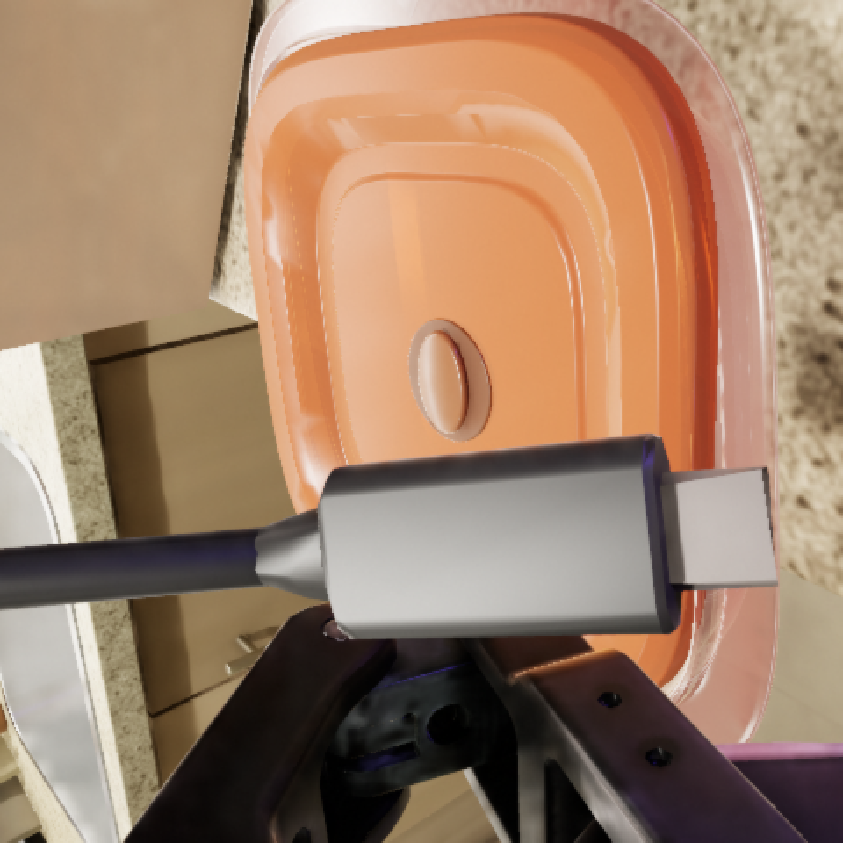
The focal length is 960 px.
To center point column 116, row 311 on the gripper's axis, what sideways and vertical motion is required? To center point column 116, row 311 on the tool axis, the gripper moves 18.9 centimeters to the left and 2.8 centimeters down.
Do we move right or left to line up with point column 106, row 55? To reach point column 106, row 55, the hand has to go left.
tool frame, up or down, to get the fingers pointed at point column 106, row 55 In the end effector's frame, the vertical direction toward point column 106, row 55 is up.
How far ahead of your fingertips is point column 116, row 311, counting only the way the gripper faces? The axial distance from the jaws to point column 116, row 311 is 23.9 centimeters.
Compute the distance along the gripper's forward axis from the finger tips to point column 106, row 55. Counting only the direction the gripper points, point column 106, row 55 is ahead of the jaw tips by 18.7 centimeters.
